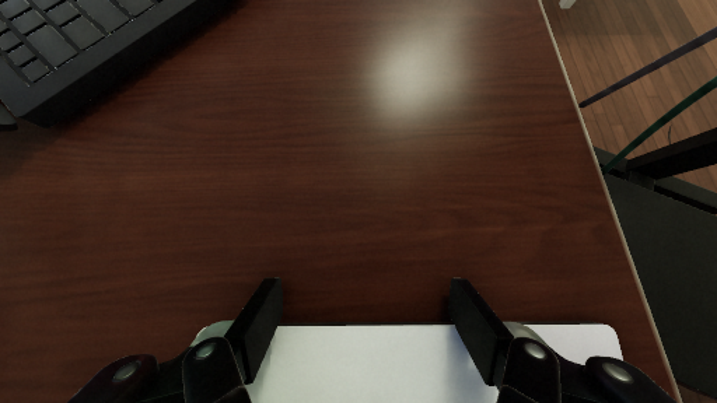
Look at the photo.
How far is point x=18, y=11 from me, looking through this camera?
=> approximately 14.8 cm
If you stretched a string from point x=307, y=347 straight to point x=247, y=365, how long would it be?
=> approximately 3.2 cm
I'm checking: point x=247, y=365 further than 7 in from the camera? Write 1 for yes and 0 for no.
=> 0
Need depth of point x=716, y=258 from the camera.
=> approximately 64.7 cm
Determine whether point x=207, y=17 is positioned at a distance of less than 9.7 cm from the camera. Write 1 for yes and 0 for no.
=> 0
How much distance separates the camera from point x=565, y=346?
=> approximately 10.6 cm
